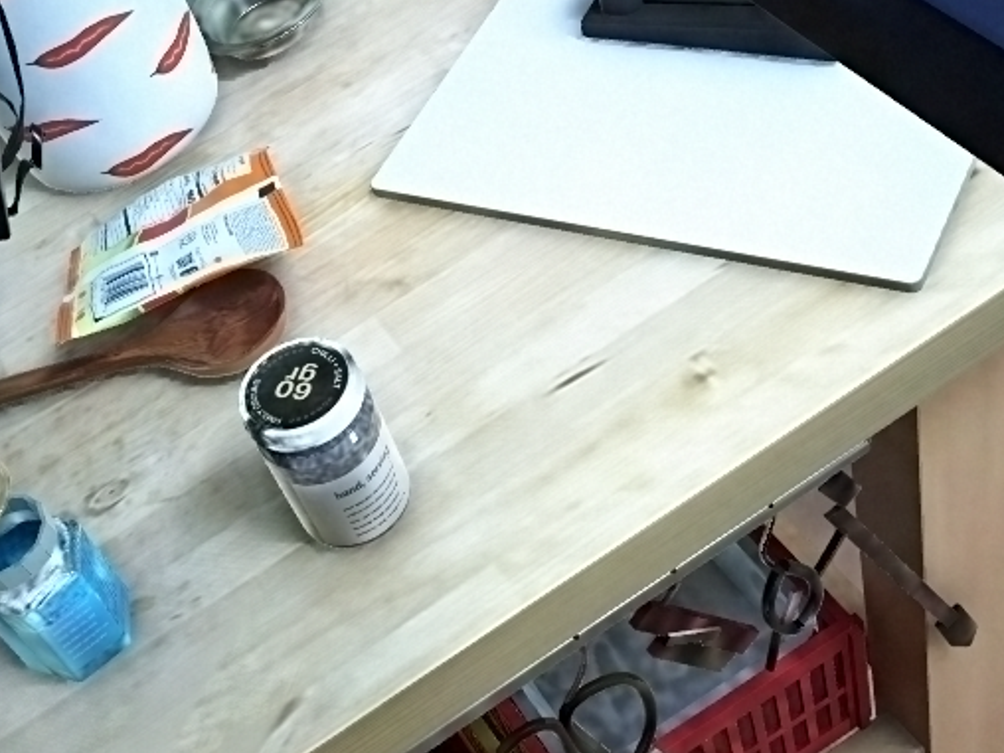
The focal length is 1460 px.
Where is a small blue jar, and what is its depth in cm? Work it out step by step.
Location: (44, 574)
Edge pixels: (0, 636), (94, 545)
Size in the image = sqrt((94 - 0)^2 + (636 - 545)^2) = 131 px
True size ≈ 5.7 cm
Depth = focal length * true size / size in the image = 1460 * 5.7 / 131 = 63.5 cm
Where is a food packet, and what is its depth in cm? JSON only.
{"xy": [174, 255], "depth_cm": 76.3}
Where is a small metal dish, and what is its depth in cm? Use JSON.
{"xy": [240, 16], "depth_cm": 94.8}
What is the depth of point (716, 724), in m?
0.980
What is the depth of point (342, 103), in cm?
86.5
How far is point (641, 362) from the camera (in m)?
0.674
